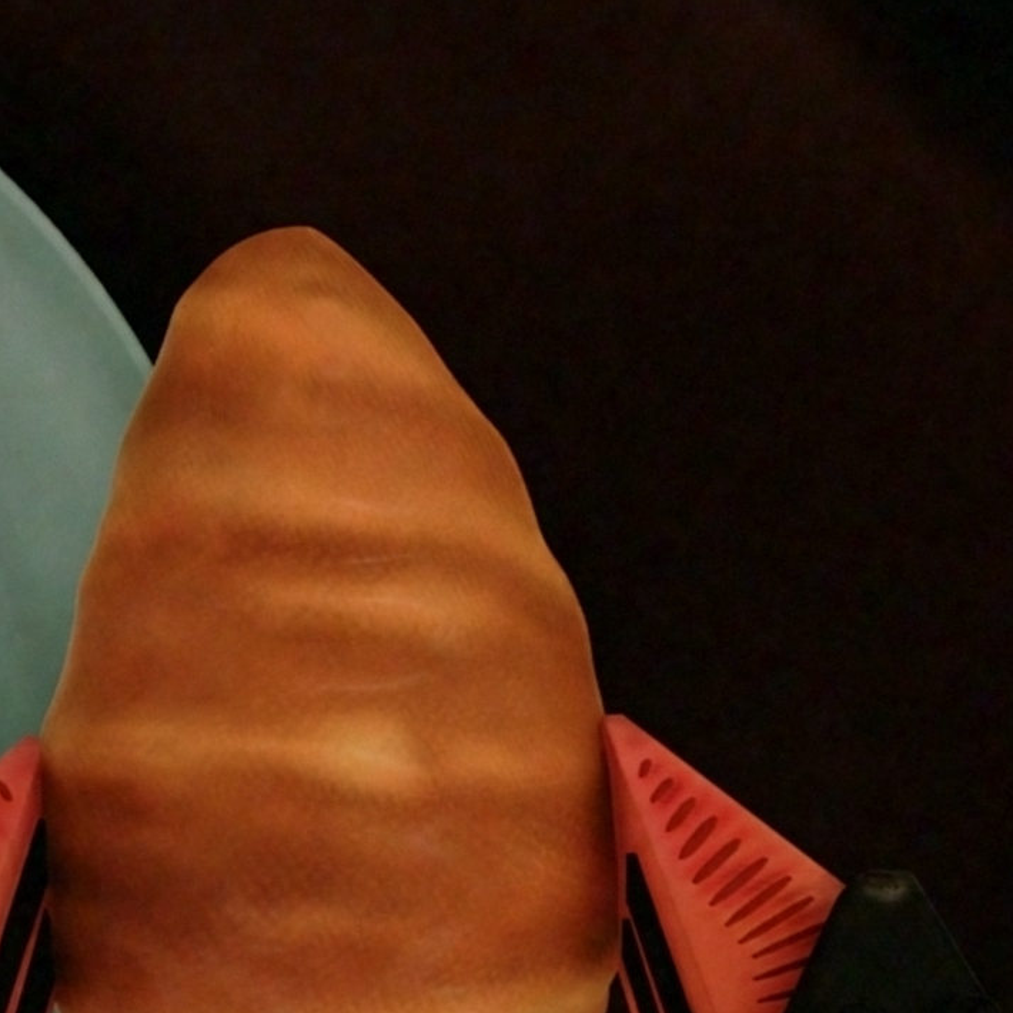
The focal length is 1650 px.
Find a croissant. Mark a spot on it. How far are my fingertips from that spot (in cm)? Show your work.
Where the fingertips would meet: at (334, 807), depth: about 20.0 cm
Croissant: at (383, 695), depth: about 17.4 cm
Ahead = object depth - fingertip depth = 17.4 - 20.0 = -2.6 cm
Right of the fingertips: about 0.5 cm
Down from the fingertips: about -1.7 cm
Straight-line distance = sqrt(ahead^2 + right^2 + down^2) = sqrt((-2.6)^2 + 0.5^2 + (-1.7)^2) = 3.1 cm
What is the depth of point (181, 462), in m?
0.185
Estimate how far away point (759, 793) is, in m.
0.272
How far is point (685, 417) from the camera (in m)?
0.276
